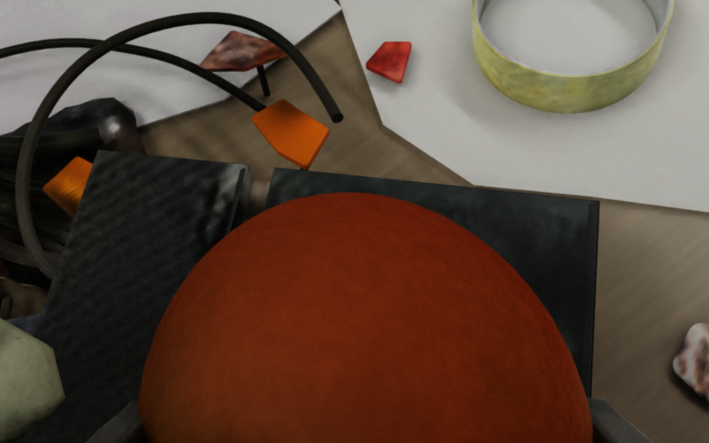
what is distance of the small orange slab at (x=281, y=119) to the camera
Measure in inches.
12.6 in
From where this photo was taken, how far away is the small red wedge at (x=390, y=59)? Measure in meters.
0.392 m
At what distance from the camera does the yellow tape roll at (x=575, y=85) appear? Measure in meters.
0.363 m
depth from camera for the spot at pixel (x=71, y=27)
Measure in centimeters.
41.7 cm
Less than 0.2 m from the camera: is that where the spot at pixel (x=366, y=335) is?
Yes
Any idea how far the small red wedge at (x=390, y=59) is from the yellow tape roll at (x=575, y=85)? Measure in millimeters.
80 mm
